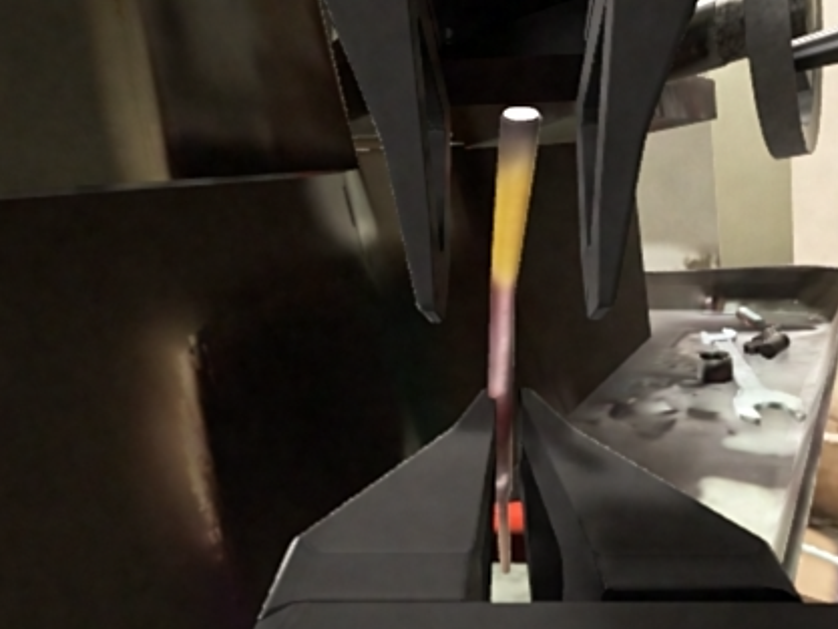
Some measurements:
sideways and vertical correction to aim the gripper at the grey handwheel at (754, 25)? Jog 0.097m to the right and 0.096m up.
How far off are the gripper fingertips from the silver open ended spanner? Around 0.284m, I'd say.
